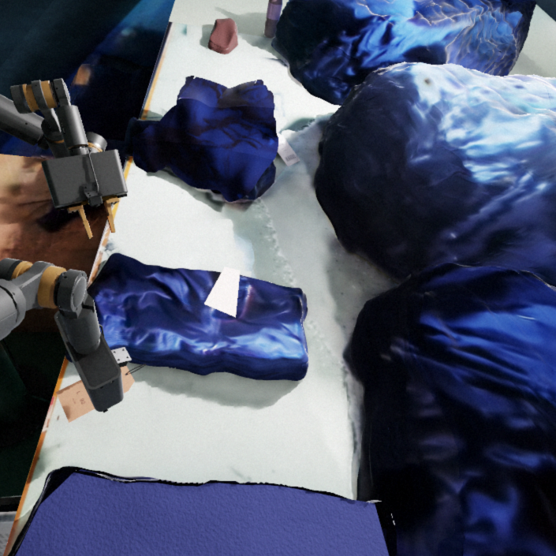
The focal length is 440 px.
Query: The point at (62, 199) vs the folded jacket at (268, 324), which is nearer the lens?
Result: The point at (62, 199)
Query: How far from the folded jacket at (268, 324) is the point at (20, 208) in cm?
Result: About 99.1 centimeters
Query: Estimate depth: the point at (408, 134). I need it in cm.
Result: About 108.4 centimeters
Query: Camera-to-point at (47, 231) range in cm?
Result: About 135.1 centimeters
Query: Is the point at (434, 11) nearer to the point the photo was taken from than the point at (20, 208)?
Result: No
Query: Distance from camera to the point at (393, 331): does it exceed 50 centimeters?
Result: Yes
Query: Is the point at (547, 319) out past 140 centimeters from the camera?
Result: No
